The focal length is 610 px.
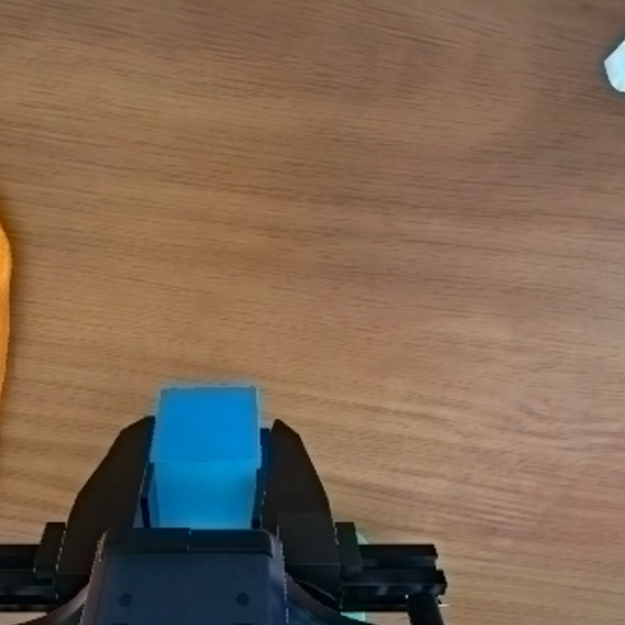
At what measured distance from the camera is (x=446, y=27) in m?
0.180

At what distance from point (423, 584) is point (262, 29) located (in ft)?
0.479

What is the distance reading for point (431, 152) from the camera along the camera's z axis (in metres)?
0.197

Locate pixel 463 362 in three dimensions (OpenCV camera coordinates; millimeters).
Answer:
(55, 19, 239)

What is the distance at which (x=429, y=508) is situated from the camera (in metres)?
0.279

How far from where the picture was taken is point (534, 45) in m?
0.185

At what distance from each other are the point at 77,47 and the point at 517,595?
0.313m

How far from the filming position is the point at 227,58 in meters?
0.176

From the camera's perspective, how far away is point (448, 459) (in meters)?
0.265

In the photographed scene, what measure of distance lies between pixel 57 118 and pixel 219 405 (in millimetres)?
99

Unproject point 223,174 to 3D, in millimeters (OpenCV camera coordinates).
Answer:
(-29, -43, 193)

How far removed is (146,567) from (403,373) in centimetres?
16.6

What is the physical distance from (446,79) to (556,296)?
8.8cm

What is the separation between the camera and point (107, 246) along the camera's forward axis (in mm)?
200

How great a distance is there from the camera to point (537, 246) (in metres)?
0.218

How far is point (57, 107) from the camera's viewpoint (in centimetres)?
17.6

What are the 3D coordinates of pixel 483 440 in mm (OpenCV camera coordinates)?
(69, 53, 261)

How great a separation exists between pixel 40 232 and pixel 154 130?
0.052 meters
